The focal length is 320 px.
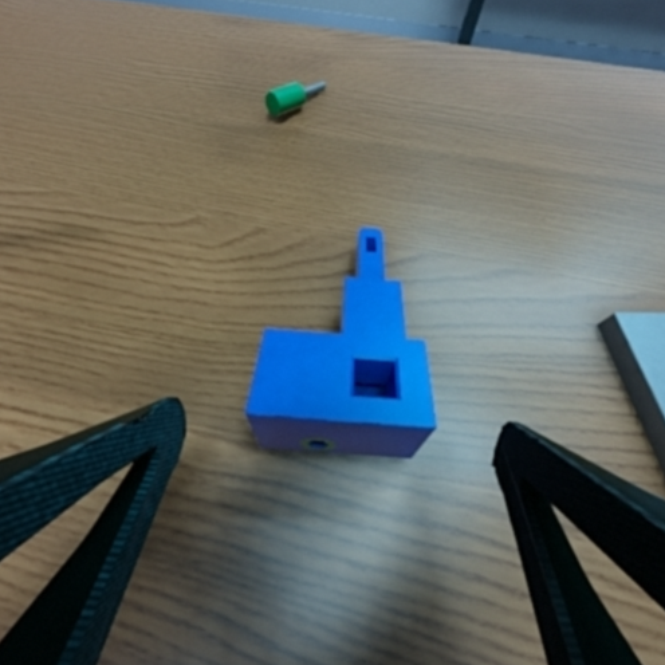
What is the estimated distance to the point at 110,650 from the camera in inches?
3.97

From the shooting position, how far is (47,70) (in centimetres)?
26.5

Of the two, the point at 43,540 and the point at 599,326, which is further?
the point at 599,326

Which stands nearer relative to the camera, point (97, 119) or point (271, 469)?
point (271, 469)

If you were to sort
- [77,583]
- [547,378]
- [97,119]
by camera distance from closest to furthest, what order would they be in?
[77,583]
[547,378]
[97,119]

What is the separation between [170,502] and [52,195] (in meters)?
0.199

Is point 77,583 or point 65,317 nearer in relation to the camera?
point 77,583

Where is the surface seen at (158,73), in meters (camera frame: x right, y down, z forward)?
(-0.143, -0.214, 0.268)

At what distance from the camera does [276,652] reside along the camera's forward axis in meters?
0.102

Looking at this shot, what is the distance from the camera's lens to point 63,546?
11.4cm

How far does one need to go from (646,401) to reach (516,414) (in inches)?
2.12

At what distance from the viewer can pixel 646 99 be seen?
0.893 ft

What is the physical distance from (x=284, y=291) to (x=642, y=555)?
151 mm

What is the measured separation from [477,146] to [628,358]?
0.172 metres

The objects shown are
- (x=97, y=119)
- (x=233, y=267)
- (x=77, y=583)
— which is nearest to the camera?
(x=77, y=583)

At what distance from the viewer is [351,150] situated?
22.7 cm

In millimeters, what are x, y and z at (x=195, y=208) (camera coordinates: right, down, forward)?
(-83, -75, 196)

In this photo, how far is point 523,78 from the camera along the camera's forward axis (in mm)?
283

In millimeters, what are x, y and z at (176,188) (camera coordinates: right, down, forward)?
(-98, -90, 203)

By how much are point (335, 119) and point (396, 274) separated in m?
0.148

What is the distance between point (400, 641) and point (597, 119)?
35.8cm

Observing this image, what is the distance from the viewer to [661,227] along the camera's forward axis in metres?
0.201

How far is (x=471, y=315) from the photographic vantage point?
0.543 feet
